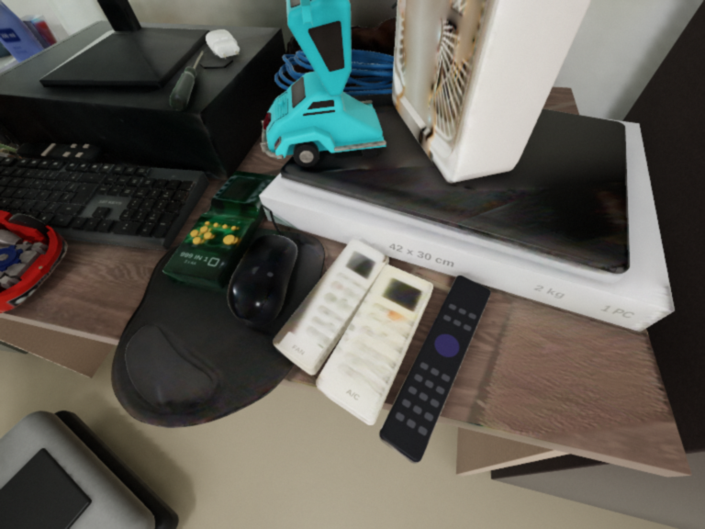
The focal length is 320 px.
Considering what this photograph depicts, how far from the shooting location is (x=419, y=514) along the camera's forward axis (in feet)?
2.683

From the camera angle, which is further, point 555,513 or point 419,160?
point 555,513

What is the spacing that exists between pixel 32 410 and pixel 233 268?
117.8 cm

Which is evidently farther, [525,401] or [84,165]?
[84,165]

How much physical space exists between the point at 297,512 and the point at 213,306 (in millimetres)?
770

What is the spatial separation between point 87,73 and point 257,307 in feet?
1.408

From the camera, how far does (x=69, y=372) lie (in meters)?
1.080

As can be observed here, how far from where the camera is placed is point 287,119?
1.123 feet

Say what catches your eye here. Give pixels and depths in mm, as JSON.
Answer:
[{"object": "television remote control", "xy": [437, 379], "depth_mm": 277}, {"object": "teal toy car", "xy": [315, 114], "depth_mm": 340}, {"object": "cream remote control", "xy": [390, 309], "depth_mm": 315}, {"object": "white remote control", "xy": [323, 317], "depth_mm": 311}, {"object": "flat white box", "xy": [638, 307], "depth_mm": 287}]

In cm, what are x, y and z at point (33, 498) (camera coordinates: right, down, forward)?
(-69.7, 51.1, 70.0)

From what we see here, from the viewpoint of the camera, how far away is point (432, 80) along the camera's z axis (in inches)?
13.10

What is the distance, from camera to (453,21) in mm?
276

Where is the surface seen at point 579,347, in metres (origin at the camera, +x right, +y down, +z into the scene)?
(0.216, 0.079, 0.305)

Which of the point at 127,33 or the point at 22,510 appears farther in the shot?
the point at 22,510

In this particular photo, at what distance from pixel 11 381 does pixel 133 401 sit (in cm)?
125.0

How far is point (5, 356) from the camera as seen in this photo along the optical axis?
3.687ft

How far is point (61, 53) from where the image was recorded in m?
0.517

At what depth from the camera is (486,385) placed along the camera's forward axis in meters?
0.289
